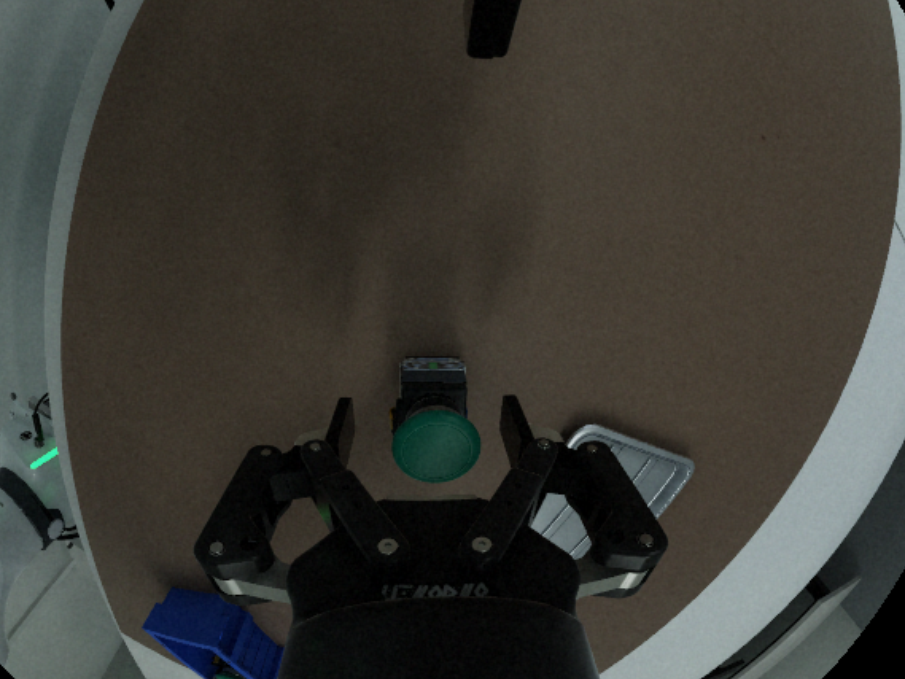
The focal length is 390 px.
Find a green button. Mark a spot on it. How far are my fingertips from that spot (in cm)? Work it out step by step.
Where the fingertips would meet: at (427, 405), depth ≈ 19.0 cm
Green button: at (438, 425), depth ≈ 15.6 cm
Ahead = object depth − fingertip depth = 15.6 − 19.0 = -3.4 cm
Right of the fingertips ≈ 0.4 cm
Down from the fingertips ≈ -0.1 cm
Distance = √(ahead² + right² + down²) = √((-3.4)² + 0.4² + (-0.1)²) = 3.4 cm
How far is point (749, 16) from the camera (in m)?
0.176
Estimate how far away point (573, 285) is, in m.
0.224
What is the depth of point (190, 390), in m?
0.241
